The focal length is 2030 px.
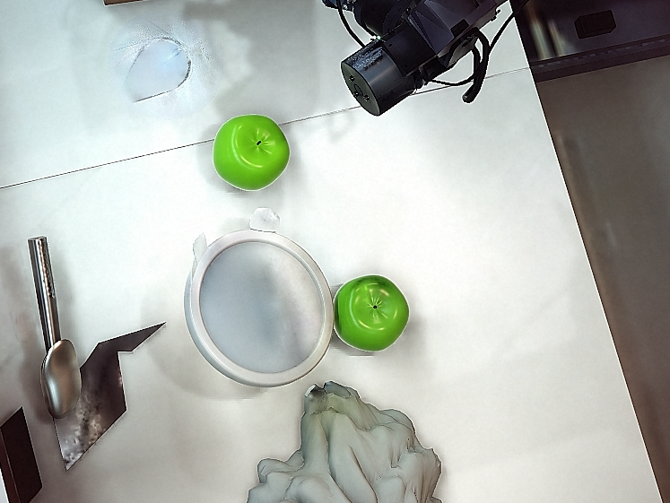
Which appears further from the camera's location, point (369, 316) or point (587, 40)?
point (587, 40)

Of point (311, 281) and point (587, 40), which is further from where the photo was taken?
point (587, 40)

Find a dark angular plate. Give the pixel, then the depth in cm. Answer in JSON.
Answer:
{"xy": [107, 402], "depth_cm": 208.6}

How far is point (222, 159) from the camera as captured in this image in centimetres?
210.6

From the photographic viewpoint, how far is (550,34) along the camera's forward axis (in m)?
2.933

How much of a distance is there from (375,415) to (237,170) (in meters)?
0.292

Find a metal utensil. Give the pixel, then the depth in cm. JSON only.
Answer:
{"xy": [55, 374], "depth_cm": 203.4}

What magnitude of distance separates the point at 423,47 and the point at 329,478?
1.504 ft

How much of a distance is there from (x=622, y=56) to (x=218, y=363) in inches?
47.00

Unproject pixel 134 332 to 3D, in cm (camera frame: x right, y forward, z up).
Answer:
(-20.7, 210.7, -8.4)

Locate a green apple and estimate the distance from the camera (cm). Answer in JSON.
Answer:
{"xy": [375, 319], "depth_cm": 209.8}

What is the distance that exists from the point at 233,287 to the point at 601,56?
1097 mm

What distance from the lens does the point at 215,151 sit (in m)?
2.116

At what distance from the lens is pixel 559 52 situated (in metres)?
2.929

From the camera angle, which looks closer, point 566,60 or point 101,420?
point 101,420

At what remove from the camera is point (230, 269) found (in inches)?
80.60

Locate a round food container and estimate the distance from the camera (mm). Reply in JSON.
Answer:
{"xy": [189, 299], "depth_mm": 2014}

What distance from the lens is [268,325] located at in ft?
6.724

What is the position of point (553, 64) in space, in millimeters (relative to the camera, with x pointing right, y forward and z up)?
(318, 2951, 272)

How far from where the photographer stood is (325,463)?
2.065 m

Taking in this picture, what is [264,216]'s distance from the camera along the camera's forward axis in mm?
2080
